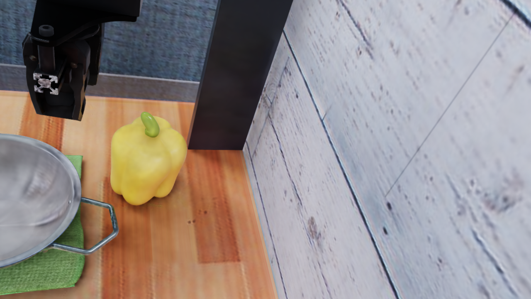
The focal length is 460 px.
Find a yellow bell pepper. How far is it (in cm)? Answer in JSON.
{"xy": [151, 155], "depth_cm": 28.6}
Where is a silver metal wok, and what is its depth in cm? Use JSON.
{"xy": [31, 200], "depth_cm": 29.3}
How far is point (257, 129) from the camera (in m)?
0.350
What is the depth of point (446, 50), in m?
0.157
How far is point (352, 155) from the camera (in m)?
0.215
